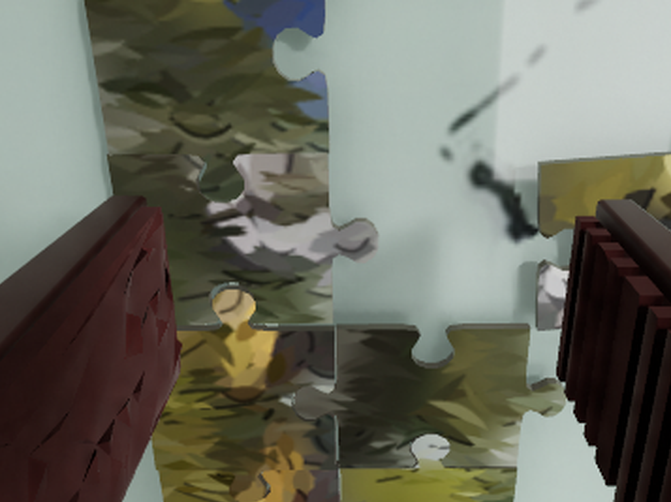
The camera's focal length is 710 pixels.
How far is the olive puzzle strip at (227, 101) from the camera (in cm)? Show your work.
True span ≈ 3.2 cm
Opposite edges: (99, 101), (328, 101)
Span in the image = 328 - 99 = 229 px
Distance = focal length × true span / span in the image = 710 × 3.2 / 229 = 9.9 cm
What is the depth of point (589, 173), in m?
0.105
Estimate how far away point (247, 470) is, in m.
0.125
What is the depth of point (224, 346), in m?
0.115
